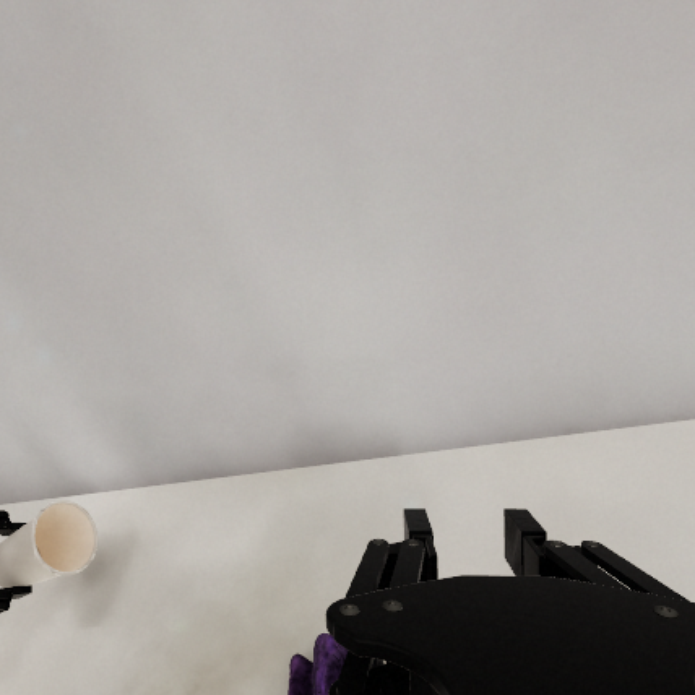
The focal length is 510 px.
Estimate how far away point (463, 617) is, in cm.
11.3
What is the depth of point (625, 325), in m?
0.385
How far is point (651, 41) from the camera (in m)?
0.288
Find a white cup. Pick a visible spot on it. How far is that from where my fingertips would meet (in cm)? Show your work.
Where the fingertips would meet: at (466, 535), depth ~ 18.2 cm
White cup: at (69, 538), depth ~ 53.3 cm
Forward = object depth - fingertip depth = 53.3 - 18.2 = 35.1 cm
Right of the fingertips ~ -30.9 cm
Down from the fingertips ~ 13.4 cm
Total distance = sqrt(forward**2 + right**2 + down**2) = sqrt(35.1**2 + (-30.9)**2 + 13.4**2) = 48.6 cm
